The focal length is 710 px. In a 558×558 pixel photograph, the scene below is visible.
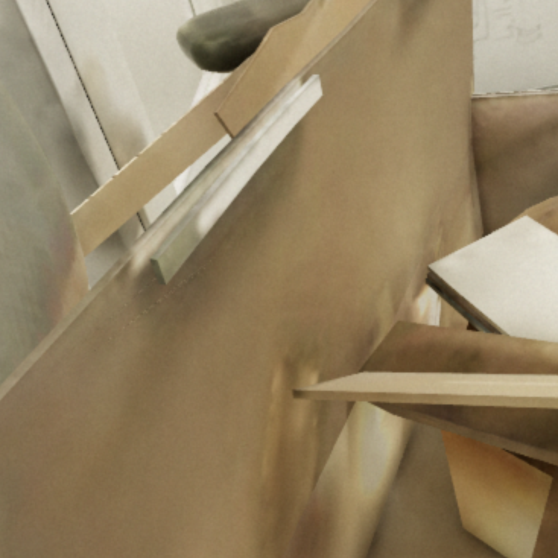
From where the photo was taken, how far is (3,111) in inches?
16.00

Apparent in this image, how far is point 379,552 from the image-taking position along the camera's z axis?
373mm

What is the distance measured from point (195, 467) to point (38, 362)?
79mm

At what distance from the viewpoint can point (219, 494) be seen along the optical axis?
0.776 ft

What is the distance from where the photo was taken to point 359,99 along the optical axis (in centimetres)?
29.8

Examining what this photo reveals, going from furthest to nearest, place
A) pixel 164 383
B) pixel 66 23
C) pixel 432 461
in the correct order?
pixel 66 23
pixel 432 461
pixel 164 383

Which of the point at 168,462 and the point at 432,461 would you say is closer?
the point at 168,462

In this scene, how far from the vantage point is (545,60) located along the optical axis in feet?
5.62

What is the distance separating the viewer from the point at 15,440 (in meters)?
0.15

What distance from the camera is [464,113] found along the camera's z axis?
479 millimetres

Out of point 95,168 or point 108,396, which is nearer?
point 108,396

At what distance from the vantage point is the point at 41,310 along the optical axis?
39.3 cm

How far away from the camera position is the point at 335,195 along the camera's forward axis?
11.35 inches

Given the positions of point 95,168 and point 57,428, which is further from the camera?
point 95,168

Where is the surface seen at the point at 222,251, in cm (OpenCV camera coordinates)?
(-1.7, -0.9, 21.6)

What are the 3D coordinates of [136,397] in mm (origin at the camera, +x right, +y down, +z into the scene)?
(-36, 30, 189)

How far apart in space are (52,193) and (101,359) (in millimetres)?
292

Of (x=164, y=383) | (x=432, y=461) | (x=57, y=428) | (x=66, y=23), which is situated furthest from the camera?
(x=66, y=23)

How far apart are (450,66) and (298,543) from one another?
0.946 ft

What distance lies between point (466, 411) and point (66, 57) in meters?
0.68

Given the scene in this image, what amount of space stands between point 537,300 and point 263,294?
6.51 inches

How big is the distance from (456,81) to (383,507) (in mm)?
262

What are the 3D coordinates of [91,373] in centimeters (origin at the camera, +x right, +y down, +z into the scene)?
(-4.3, 2.1, 17.2)
